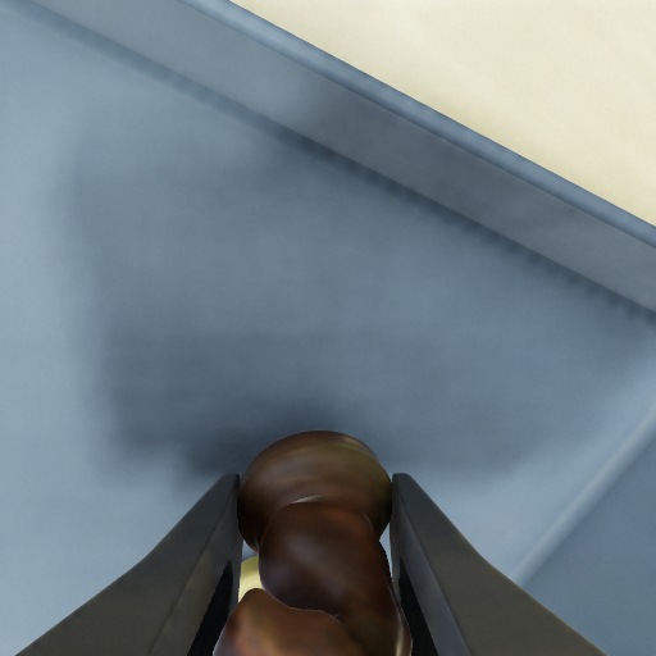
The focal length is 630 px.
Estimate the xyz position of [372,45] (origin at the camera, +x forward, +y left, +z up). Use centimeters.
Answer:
(10.4, -0.7, 4.7)

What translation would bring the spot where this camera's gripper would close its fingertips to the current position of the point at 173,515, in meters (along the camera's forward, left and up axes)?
(0.030, 0.034, -0.012)

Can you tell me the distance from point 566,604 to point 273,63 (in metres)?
0.14

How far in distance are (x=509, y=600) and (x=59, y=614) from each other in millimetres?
134

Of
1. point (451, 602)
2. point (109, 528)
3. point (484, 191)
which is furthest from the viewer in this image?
point (109, 528)

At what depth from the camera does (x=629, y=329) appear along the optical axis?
12.7 cm

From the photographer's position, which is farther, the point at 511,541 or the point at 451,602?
the point at 511,541

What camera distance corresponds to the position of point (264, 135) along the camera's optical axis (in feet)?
0.35

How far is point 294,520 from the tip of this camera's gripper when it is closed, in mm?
19

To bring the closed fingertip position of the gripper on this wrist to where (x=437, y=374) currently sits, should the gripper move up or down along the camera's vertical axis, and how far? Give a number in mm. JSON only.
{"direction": "up", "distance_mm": 22}

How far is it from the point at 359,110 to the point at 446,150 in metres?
0.01

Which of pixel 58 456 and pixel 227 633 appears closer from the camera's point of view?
pixel 227 633

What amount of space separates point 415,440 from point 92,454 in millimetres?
71

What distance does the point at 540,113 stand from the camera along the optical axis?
0.360ft

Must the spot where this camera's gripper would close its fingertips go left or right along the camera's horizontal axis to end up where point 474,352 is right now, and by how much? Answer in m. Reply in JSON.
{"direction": "right", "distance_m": 0.032}

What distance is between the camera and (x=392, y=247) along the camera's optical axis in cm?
11.8

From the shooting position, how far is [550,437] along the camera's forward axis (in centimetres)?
13.9

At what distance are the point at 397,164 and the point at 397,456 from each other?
0.07 metres

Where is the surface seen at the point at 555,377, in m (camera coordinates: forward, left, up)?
(0.132, -0.048, -0.010)

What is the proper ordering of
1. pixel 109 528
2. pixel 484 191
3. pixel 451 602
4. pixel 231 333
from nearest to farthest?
pixel 451 602
pixel 484 191
pixel 231 333
pixel 109 528

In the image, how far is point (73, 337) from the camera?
12.4cm

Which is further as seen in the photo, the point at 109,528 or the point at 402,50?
the point at 109,528

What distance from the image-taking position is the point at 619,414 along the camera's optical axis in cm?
13.7

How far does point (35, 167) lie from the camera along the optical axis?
0.357 feet

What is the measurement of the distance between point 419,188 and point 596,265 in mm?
34

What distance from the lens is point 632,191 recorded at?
11.7 cm

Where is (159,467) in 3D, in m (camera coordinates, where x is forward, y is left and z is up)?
(0.140, 0.038, -0.031)
